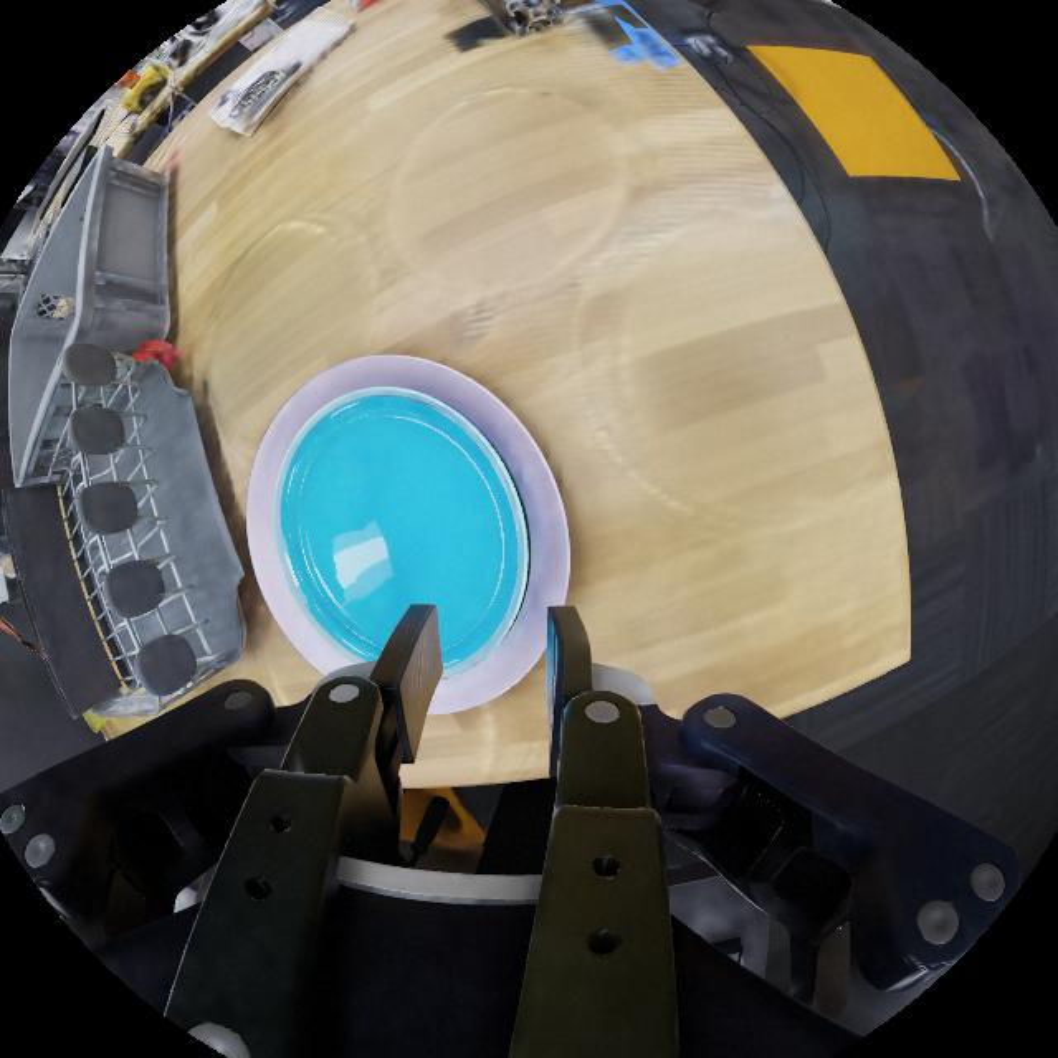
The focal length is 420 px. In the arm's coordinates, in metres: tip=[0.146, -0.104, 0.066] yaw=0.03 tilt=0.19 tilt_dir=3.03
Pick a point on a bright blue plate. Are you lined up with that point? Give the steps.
Bright blue plate: pixel (369, 538)
Where the gripper would land: (557, 533)
Gap right in the image ≈ -0.119 m
Gap up in the image ≈ -0.009 m
Image right, in the arm's axes = (cos(yaw), sin(yaw)) = (cos(0.03), sin(0.03)) = (1.000, 0.030)
Image up, in the arm's axes = (-sin(yaw), cos(yaw)) = (-0.030, 1.000)
Move = gap right × image right + gap up × image up = -0.119 × (1.000, 0.030) + (-0.009) × (-0.030, 1.000) = (-0.119, -0.013) m
Target = tip + move = (0.146, -0.104) + (-0.119, -0.013) = (0.027, -0.117) m
Distance to move = √((-0.119)² + (-0.013)²) = 0.120 m
Lined up (within 0.02 m)? 0.120 ≥ 0.02, so no
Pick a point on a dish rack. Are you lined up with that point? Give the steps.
Dish rack: pixel (172, 612)
Where the gripper would land: (557, 533)
Gap right in the image ≈ -0.386 m
Gap up in the image ≈ -0.100 m
Image right, in the arm's axes = (cos(yaw), sin(yaw)) = (cos(0.03), sin(0.03)) = (1.000, 0.030)
Image up, in the arm's axes = (-sin(yaw), cos(yaw)) = (-0.030, 1.000)
Move = gap right × image right + gap up × image up = -0.386 × (1.000, 0.030) + (-0.100) × (-0.030, 1.000) = (-0.383, -0.112) m
Target = tip + move = (0.146, -0.104) + (-0.383, -0.112) = (-0.237, -0.216) m
Distance to move = √((-0.383)² + (-0.112)²) = 0.399 m
Lined up (within 0.02 m)? 0.399 ≥ 0.02, so no
